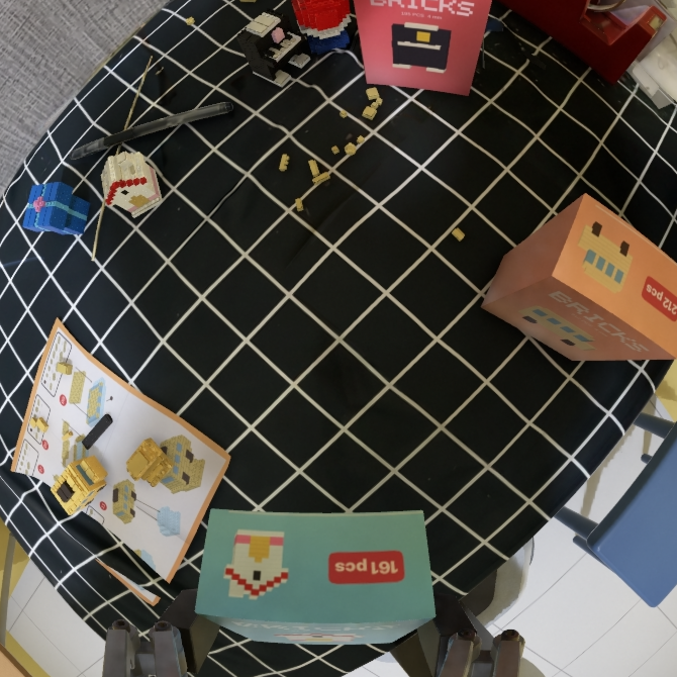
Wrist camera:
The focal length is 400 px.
### distance from camera to pixel [124, 386]?
0.267 m

### Which is at a greater distance from the camera, the white toy brick model at [132, 188] or the orange product box at [562, 284]?
The white toy brick model

### For the log: distance between the red tape dispenser at [610, 50] and the paper instruction manual at [83, 399]?
0.513 m

### What depth would a depth sensor at the camera report for pixel [462, 49]?
0.196 m

